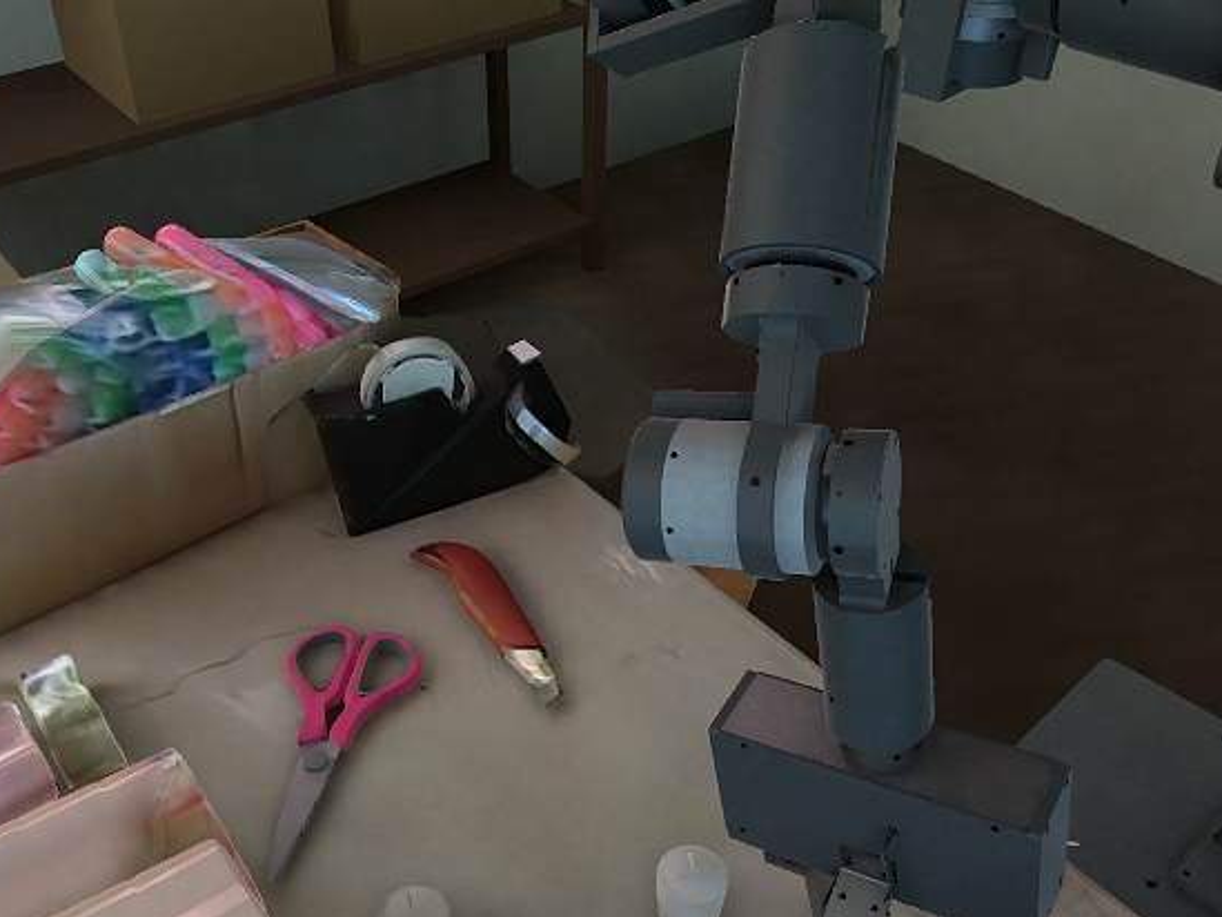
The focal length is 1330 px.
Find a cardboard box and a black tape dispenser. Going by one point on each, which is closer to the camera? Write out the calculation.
Cardboard box: at (25, 521), depth ≈ 88.6 cm
Black tape dispenser: at (486, 450), depth ≈ 101.2 cm
Compare the depths: 88.6 < 101.2
Closer: cardboard box
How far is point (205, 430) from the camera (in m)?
0.934
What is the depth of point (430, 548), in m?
0.969
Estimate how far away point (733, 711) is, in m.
0.639
